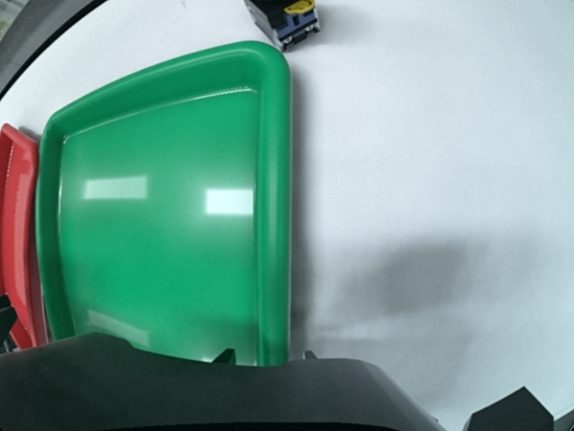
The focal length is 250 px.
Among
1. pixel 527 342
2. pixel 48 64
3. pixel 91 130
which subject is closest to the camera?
pixel 527 342

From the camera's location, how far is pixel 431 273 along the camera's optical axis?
0.119m

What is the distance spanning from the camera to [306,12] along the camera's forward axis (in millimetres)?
106

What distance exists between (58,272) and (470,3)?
437 millimetres

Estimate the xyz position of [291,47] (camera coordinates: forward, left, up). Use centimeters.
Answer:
(13.1, -0.3, 10.5)

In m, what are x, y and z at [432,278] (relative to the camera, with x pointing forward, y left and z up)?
(0.119, -0.081, -0.036)

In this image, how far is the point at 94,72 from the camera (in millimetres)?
169

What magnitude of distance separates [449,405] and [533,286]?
0.334ft

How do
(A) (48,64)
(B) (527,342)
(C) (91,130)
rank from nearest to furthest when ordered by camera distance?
(B) (527,342), (C) (91,130), (A) (48,64)

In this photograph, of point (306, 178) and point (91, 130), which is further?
point (91, 130)

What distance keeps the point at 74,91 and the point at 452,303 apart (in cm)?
38.2

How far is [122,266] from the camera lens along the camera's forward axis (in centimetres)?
15.5

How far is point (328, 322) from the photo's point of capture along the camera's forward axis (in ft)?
0.431

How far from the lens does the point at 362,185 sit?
0.126 metres

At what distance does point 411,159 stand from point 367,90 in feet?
0.152

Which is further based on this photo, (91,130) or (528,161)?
(91,130)

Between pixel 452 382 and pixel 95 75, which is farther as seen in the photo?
pixel 95 75

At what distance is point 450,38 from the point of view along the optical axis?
110mm

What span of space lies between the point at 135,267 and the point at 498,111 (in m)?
0.266

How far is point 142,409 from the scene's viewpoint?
0.011 metres

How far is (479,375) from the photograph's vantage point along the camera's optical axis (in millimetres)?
111

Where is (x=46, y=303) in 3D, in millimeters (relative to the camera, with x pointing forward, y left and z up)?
(155, 242, -91)
